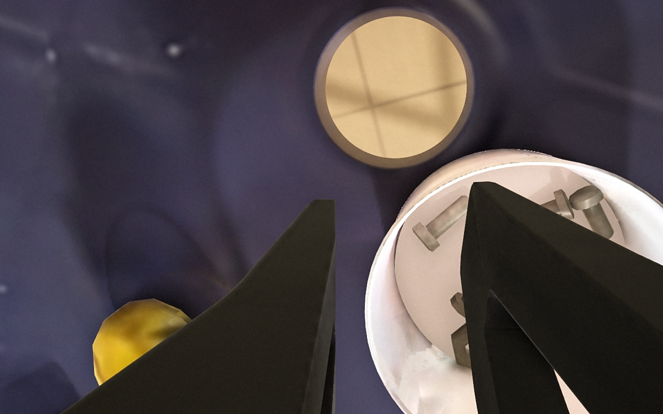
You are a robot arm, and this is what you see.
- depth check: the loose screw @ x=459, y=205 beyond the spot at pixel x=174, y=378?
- yes
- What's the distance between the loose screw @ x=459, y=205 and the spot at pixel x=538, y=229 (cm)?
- 10.4 cm
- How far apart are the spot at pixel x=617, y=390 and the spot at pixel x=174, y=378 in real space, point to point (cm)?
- 2.8 cm
